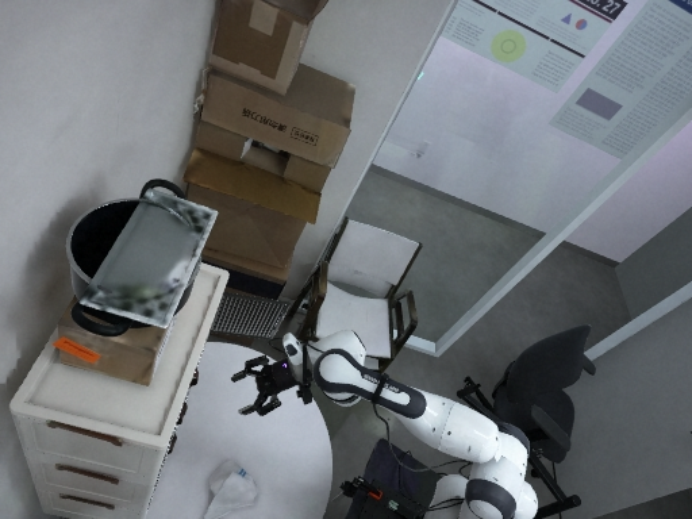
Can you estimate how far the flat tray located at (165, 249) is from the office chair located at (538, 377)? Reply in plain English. Around 2.11 m.
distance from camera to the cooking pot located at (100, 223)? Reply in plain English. Roughly 0.96 m from the viewpoint.
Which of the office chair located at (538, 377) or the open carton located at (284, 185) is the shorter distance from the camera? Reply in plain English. It's the open carton.
